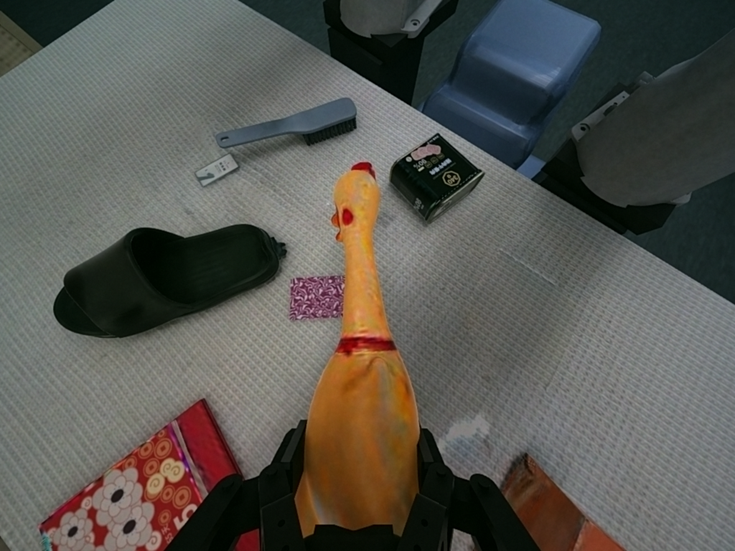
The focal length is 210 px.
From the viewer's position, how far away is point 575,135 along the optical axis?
1.066 feet

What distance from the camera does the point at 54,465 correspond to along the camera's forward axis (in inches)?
9.77

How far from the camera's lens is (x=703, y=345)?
0.283 metres

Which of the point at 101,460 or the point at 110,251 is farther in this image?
the point at 101,460

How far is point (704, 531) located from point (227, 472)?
1.764 feet

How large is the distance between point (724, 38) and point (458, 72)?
12.41 inches

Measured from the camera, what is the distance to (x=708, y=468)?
25.1 centimetres

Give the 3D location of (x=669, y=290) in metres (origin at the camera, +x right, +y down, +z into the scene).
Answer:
(0.426, 0.022, 0.300)

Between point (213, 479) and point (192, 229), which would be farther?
point (192, 229)

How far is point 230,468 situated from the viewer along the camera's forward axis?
24.1 cm

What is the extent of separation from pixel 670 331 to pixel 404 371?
41.1 cm

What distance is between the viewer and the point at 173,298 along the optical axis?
277mm

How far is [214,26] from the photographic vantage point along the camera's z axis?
41.8 cm

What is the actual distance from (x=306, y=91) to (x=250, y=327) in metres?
0.414

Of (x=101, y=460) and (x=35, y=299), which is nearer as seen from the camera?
(x=101, y=460)

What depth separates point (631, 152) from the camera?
26.7 centimetres

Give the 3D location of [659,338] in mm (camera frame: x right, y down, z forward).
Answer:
(391, 85, 285)
